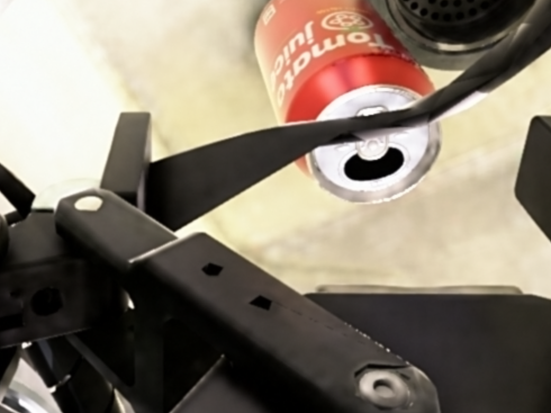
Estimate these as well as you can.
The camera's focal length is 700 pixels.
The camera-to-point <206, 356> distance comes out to 10.8 centimetres.
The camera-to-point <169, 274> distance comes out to 9.2 centimetres.
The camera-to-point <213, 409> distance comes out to 8.2 centimetres.
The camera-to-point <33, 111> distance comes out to 26.4 centimetres.
